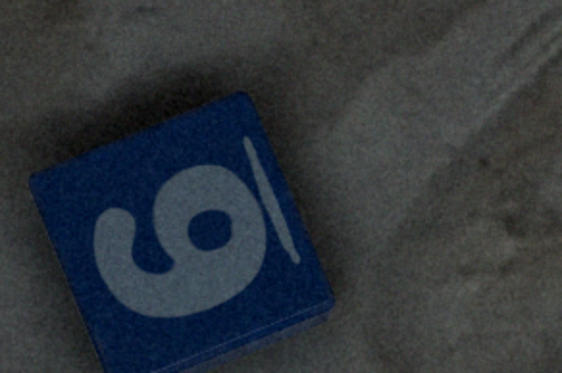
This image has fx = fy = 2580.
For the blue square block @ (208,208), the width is 0.03 meters.
